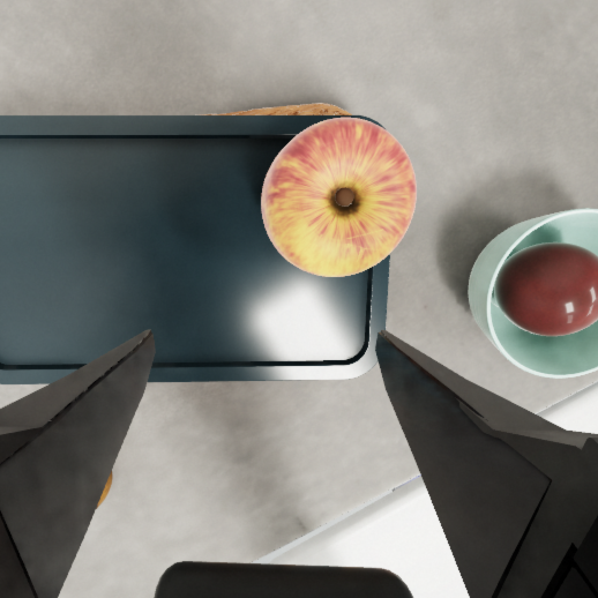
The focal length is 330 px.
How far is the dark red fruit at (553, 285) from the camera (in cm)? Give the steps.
True span ≈ 6.6 cm
Endpoints: (553, 242), (553, 335)
Span in pixels = 335 − 242 = 93 px
Depth = focal length × true span / span in pixels = 330 × 6.6 / 93 = 23.4 cm
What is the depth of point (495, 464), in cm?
7.2
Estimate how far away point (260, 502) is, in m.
0.32
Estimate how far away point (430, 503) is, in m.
0.32
